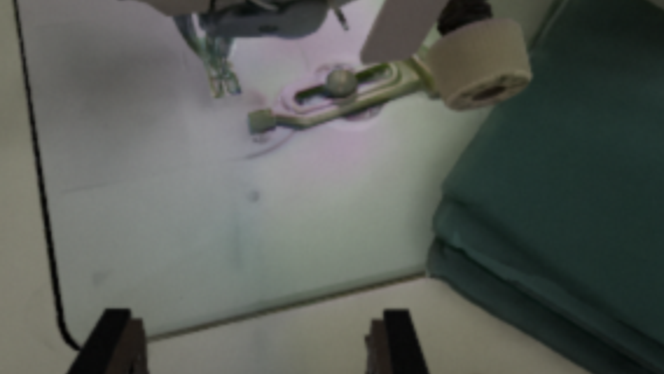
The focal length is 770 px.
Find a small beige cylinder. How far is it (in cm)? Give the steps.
Pixel: (468, 82)
Edge pixels: (435, 82), (525, 46)
Span in pixels = √((525 − 435)² + (82 − 46)²) = 97 px
Real span ≈ 1.9 cm
Depth = focal length × real span ÷ span in pixels = 770 × 1.9 ÷ 97 = 15.1 cm
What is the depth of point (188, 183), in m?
0.27
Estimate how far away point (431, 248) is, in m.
0.27
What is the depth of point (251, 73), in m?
0.28
